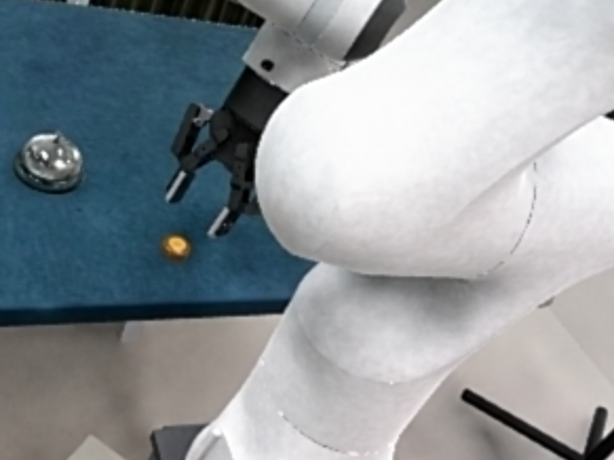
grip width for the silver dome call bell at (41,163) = 7.2 centimeters
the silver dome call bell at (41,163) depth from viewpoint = 86.4 centimeters
